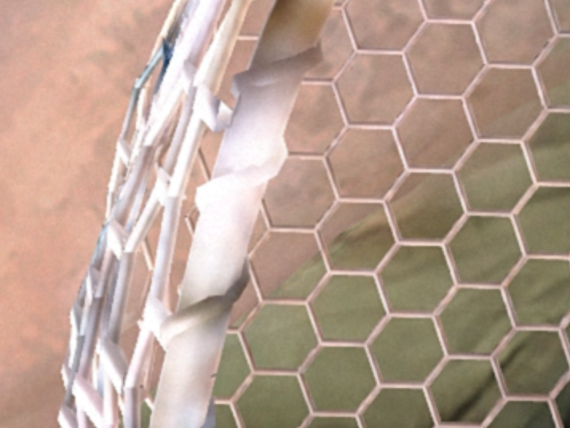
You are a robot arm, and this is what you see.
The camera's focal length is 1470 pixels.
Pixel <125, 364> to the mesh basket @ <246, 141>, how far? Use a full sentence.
The distance of pixel <125, 364> from the mesh basket @ <246, 141> is about 3 inches.

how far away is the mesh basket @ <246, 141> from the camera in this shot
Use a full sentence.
The estimated depth of the mesh basket @ <246, 141> from the camera is 8 inches.

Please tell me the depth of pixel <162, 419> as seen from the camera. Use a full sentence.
Measured from the camera, pixel <162, 419> is 8 inches away.

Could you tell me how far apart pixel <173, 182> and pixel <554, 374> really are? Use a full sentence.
The Euclidean distance from pixel <173, 182> to pixel <554, 374> measures 33 inches.

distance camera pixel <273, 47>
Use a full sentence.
The distance from the camera to pixel <273, 47> comes out to 8 inches.

